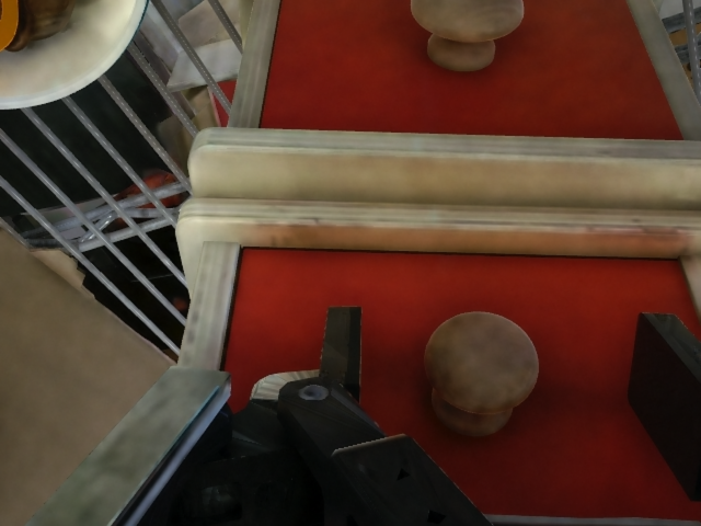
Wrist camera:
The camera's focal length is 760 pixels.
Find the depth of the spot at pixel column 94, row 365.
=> Somewhere near 41.8 centimeters.
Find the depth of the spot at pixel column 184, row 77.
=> Somewhere near 61.3 centimeters.
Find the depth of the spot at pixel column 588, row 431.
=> Somewhere near 16.7 centimeters.
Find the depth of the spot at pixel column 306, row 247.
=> Somewhere near 20.3 centimeters.
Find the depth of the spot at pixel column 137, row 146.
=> Somewhere near 78.4 centimeters.
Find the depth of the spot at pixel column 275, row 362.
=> Somewhere near 17.9 centimeters.
